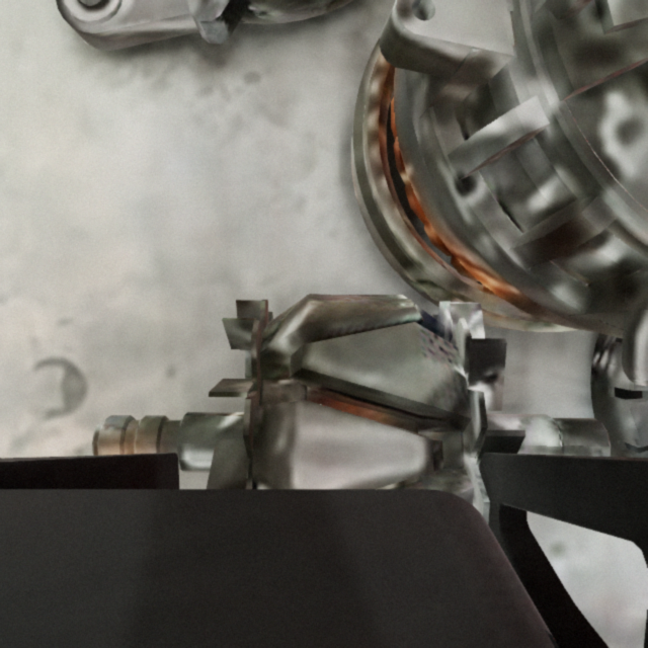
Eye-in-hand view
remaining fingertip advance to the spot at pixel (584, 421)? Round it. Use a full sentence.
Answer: The gripper's remaining advance to be level with the spot at pixel (584, 421) is 3 cm.
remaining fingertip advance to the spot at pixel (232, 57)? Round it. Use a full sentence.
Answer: The gripper's remaining advance to be level with the spot at pixel (232, 57) is 9 cm.
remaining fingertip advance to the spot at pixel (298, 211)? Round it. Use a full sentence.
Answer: The gripper's remaining advance to be level with the spot at pixel (298, 211) is 8 cm.
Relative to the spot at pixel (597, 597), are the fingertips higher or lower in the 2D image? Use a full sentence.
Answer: The fingertips are higher in the 2D image.
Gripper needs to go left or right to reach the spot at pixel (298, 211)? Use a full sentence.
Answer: In this image, the spot at pixel (298, 211) sits on the gripper's left.
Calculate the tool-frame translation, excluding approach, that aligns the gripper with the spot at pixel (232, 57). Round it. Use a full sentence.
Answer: The sideways and vertical offset from the gripper's axis to the spot at pixel (232, 57) is 3 cm to the left and 12 cm up.
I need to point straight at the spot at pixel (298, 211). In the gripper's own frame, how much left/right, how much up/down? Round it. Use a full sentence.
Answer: The alignment correction needed for the spot at pixel (298, 211) in the tool frame is 1 cm to the left and 7 cm up.
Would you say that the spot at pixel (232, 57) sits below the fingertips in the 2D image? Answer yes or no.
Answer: No.
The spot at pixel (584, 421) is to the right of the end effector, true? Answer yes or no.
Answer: Yes.
